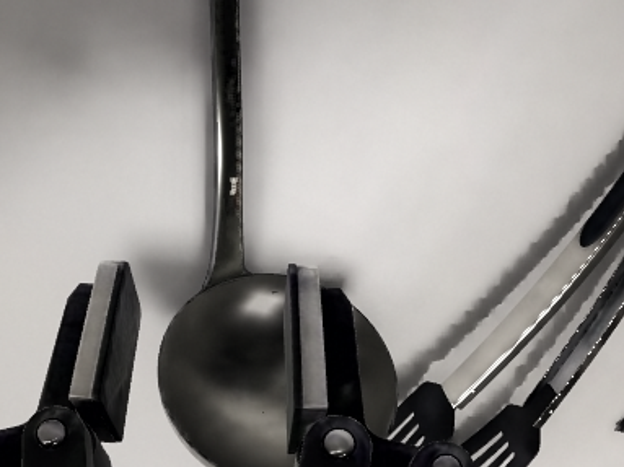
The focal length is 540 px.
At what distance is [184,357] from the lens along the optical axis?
0.680 ft

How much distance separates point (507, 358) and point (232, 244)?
0.136m

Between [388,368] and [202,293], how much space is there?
7.9 cm

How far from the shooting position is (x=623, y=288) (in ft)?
0.804

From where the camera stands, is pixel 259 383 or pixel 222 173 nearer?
pixel 222 173

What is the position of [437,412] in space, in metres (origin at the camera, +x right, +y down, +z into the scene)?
(0.063, 0.088, 0.251)

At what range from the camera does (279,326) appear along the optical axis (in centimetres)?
23.3

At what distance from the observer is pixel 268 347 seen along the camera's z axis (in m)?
0.231

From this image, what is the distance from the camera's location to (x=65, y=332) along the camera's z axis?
104 mm

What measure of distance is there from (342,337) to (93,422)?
54 millimetres

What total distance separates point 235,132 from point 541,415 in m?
0.220

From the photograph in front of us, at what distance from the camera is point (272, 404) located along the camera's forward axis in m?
0.222

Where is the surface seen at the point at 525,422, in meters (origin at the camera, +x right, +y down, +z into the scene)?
(0.123, 0.107, 0.280)

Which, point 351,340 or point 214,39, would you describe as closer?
point 351,340

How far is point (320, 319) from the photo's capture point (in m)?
0.108

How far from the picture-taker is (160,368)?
0.600ft

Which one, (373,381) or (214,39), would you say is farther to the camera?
(373,381)
